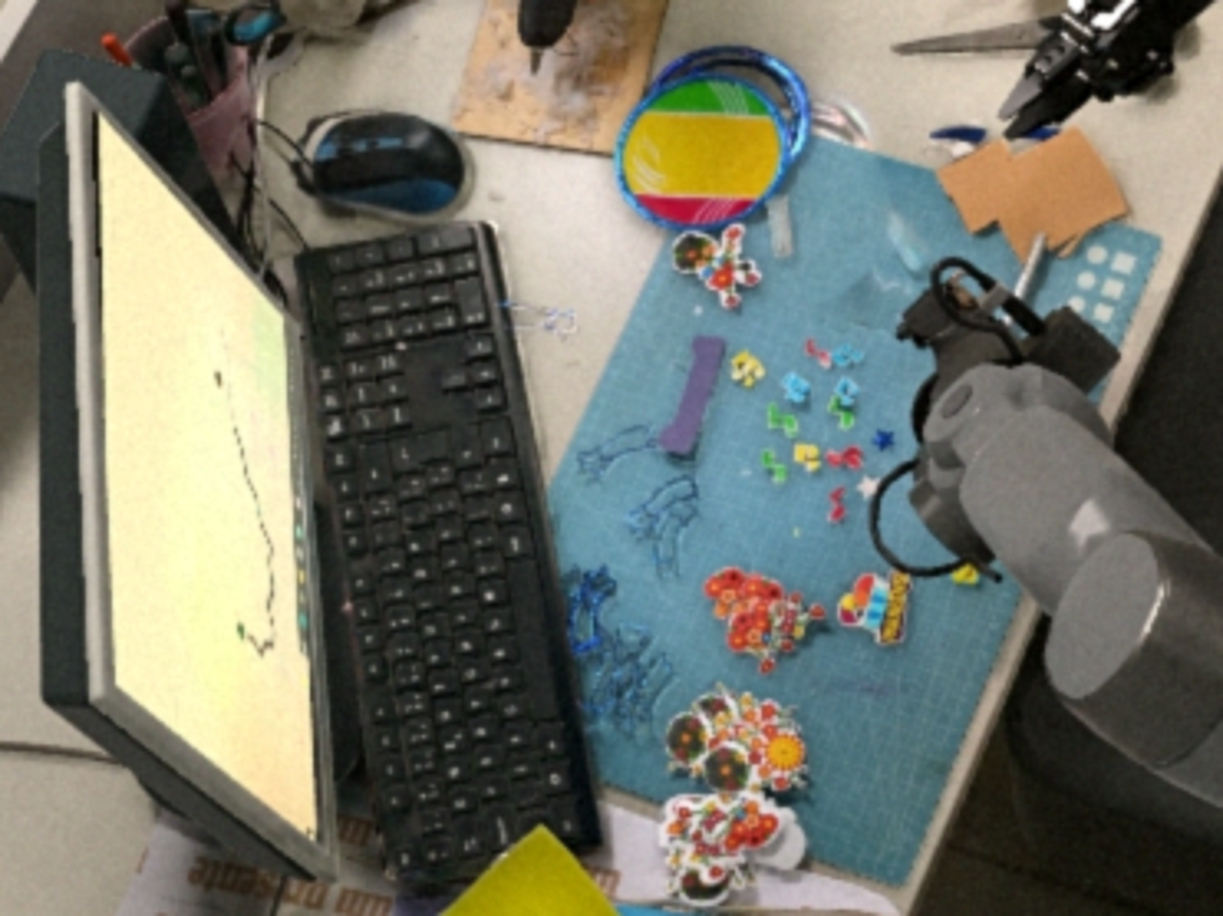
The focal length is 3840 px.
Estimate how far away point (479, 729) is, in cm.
225.9
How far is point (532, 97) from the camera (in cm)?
249.6
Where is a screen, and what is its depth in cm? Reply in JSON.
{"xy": [235, 627], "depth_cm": 211.1}
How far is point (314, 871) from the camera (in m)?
2.136
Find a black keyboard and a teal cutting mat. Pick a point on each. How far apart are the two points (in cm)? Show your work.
Black keyboard: at (407, 433), depth: about 236.6 cm
Teal cutting mat: at (911, 726), depth: about 226.8 cm
Difference across the image: about 35.4 cm
Depth difference = 236.6 - 226.8 = 9.8 cm
Total distance = sqrt(difference across the image^2 + depth difference^2) = sqrt(35.4^2 + 9.8^2) = 36.7 cm
